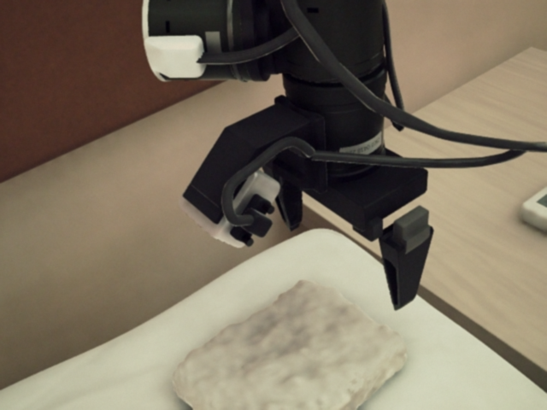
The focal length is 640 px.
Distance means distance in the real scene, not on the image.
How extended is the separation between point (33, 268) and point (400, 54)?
0.484 metres

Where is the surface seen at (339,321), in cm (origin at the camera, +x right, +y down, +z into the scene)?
(4.9, 8.6, 47.4)

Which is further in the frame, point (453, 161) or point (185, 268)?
point (185, 268)

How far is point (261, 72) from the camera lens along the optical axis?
1.128ft

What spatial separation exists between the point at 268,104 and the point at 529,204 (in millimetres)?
287

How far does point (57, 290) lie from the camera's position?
0.627 m

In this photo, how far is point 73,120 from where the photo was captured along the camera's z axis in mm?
498

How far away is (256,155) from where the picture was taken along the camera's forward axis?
334 mm

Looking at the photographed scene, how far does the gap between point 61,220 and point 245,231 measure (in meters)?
0.317

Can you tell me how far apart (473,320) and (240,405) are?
0.246m

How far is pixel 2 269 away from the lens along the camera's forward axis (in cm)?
57.9

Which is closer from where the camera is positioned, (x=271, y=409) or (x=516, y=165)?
(x=271, y=409)

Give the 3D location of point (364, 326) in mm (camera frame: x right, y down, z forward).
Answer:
(66, 88, 466)

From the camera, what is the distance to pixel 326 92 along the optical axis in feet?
1.111

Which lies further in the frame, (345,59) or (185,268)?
(185,268)

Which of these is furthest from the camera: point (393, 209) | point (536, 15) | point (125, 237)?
point (536, 15)

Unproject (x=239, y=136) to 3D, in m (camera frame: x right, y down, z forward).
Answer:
(-0.018, -0.037, 0.342)

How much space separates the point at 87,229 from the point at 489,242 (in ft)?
1.297

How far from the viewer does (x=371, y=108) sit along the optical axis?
0.849 feet

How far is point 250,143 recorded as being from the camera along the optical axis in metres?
0.335

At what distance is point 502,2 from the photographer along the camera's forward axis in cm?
86.3

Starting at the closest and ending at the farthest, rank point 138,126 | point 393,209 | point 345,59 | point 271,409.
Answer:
point 345,59 < point 393,209 < point 271,409 < point 138,126

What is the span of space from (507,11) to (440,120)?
0.631 feet
